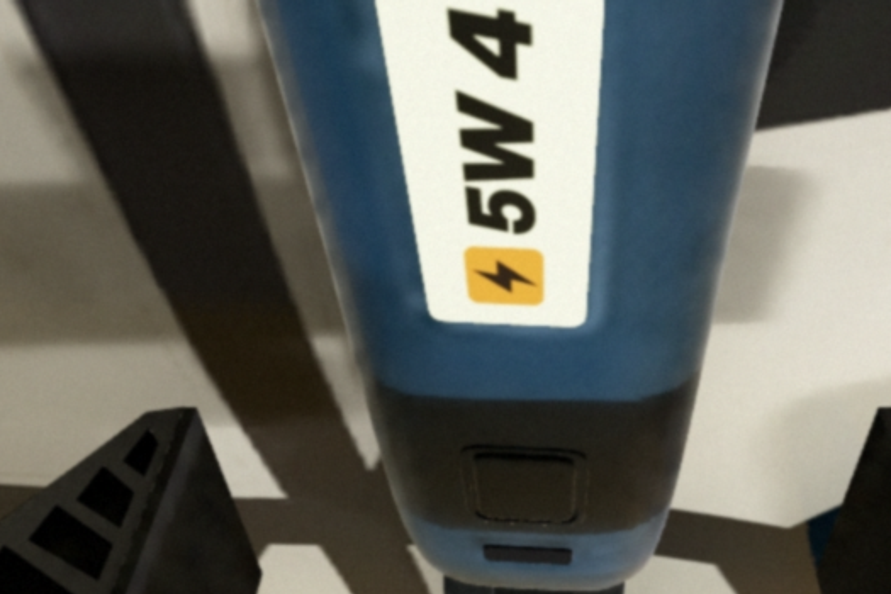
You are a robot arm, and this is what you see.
> Quick one: is the spot at [51, 138] leftward of the tool tip?
yes
> What's the camera depth reading for the spot at [51, 138] in cm? No need to be exact.
11 centimeters
